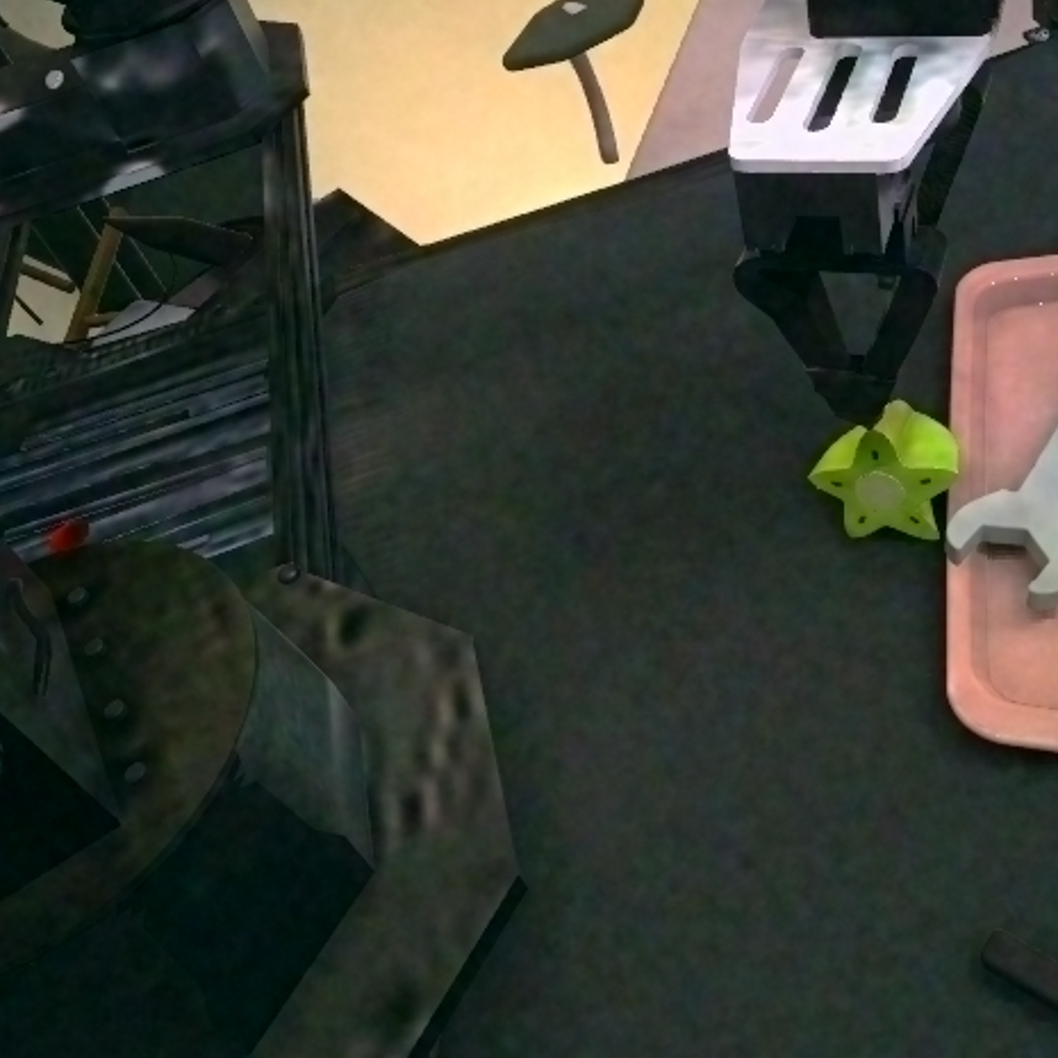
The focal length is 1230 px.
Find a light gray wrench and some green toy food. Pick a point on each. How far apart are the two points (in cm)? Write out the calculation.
Light gray wrench: pixel (1050, 506), depth ≈ 40.3 cm
Green toy food: pixel (861, 474), depth ≈ 41.7 cm
Gap across the image ≈ 6.0 cm
Depth gap = 41.7 - 40.3 = 1.4 cm
Total distance = √(gap across the image² + depth gap²) = √(6.0² + 1.4²) = 6.2 cm
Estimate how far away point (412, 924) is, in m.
0.33
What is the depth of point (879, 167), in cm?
27.6
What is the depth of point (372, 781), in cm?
36.5
